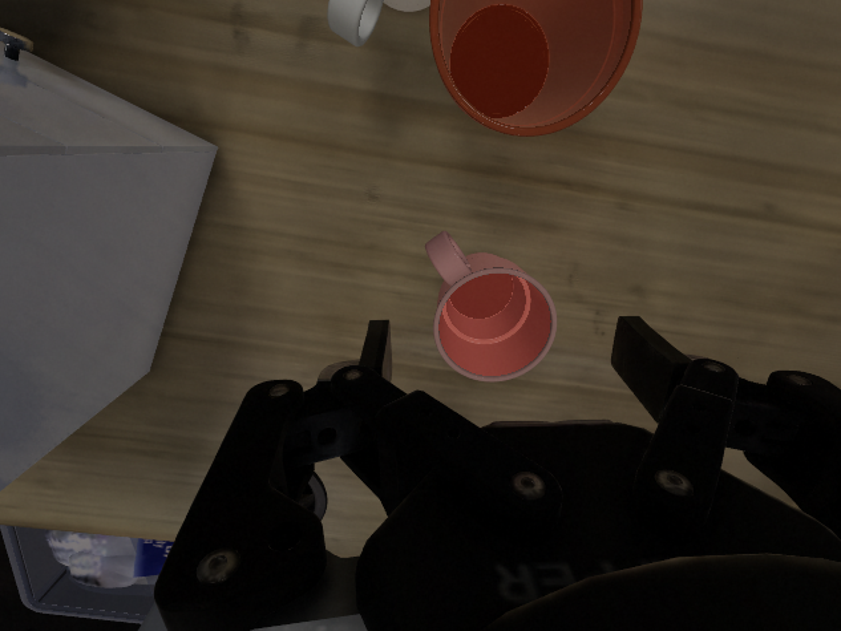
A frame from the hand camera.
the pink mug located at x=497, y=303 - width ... 5.7 cm.
